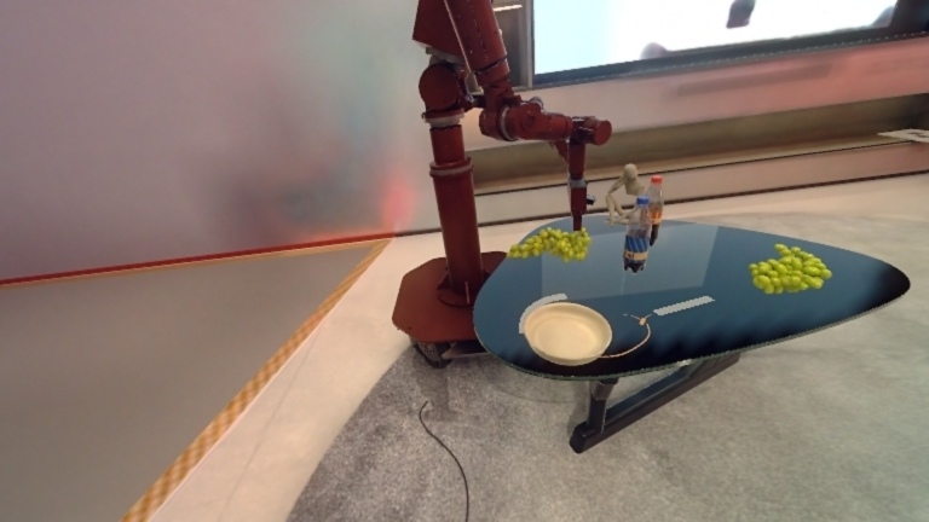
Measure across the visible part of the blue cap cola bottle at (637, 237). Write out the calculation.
True size ≈ 20.4 cm
Endpoints: (632, 272), (642, 205)
Apparent size = √((642 - 632)² + (272 - 205)²) = 68 px
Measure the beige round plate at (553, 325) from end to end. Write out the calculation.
True size ≈ 19.6 cm
Endpoints: (524, 333), (611, 333)
Apparent size = 611 - 524 = 87 px
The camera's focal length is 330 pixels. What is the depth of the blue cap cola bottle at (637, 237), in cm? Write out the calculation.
Distance from the camera = focal length · true size / apparent size = 330 · 20.4 / 68 = 99.0 cm
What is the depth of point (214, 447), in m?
1.09
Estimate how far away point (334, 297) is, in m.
1.81
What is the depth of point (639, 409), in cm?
95.7
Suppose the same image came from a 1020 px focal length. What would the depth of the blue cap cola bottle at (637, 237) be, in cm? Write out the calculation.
Distance from the camera = focal length · true size / apparent size = 1020 · 20.4 / 68 = 306.0 cm
